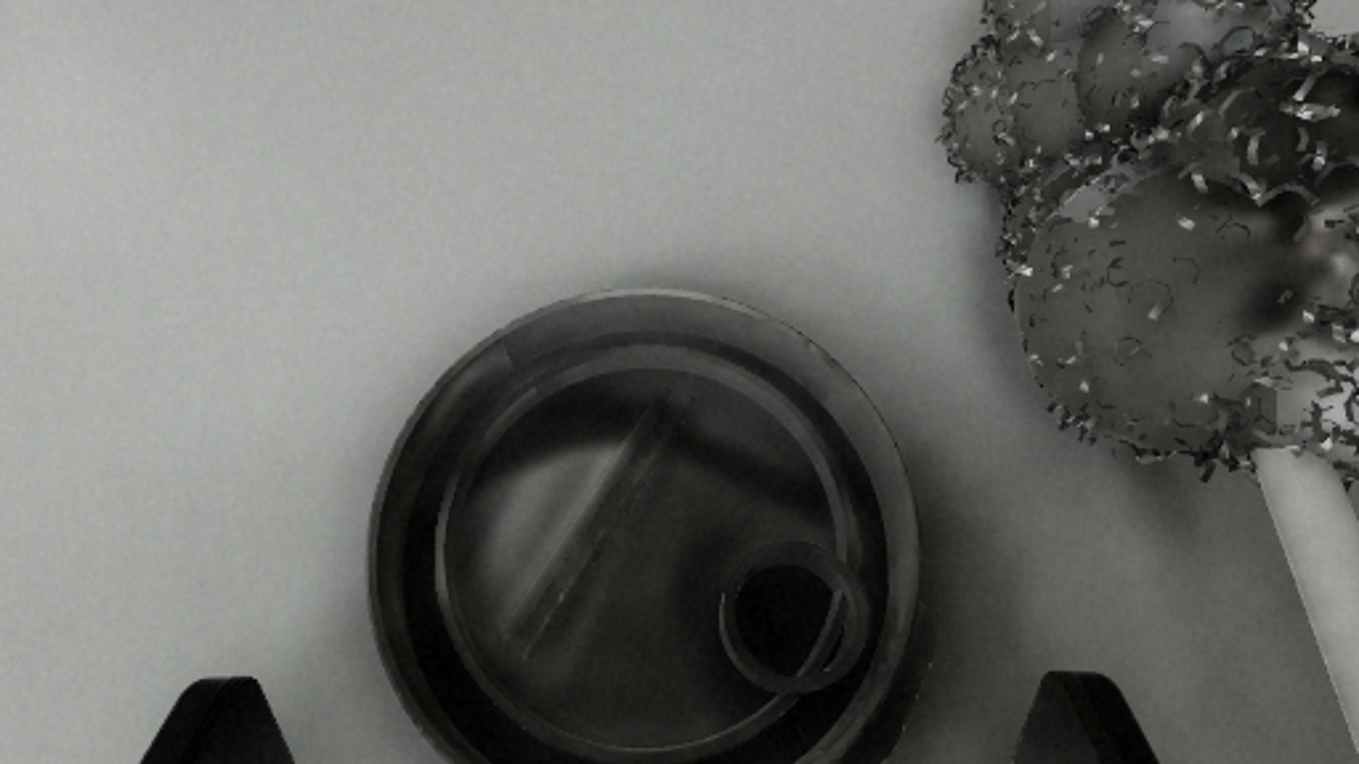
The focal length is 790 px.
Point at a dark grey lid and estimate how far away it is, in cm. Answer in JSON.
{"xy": [667, 576], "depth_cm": 12.4}
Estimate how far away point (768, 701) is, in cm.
11.6
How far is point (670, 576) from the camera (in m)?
0.12
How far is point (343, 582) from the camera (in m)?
0.13
